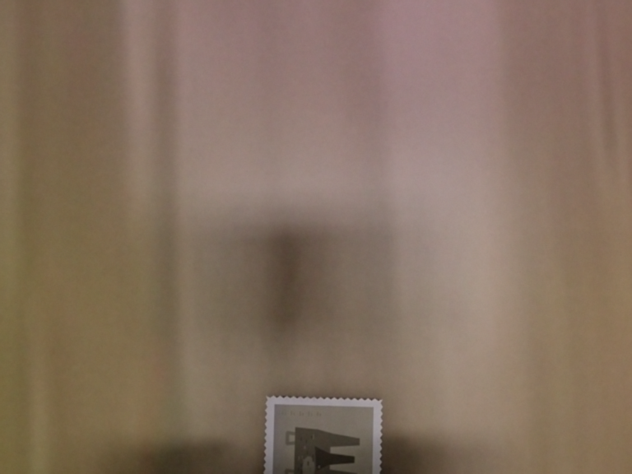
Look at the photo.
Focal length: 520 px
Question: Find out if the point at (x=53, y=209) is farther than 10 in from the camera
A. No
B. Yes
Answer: A.

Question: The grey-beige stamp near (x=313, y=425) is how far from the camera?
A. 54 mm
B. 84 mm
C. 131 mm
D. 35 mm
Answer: C.

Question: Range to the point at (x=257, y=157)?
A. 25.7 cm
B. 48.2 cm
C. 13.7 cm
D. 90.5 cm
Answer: C.

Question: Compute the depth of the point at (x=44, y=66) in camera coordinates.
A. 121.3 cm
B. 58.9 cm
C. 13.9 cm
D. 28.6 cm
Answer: C.

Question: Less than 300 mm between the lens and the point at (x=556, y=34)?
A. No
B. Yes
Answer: B.

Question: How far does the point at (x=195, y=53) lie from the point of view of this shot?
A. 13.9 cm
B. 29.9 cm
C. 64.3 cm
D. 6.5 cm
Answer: A.

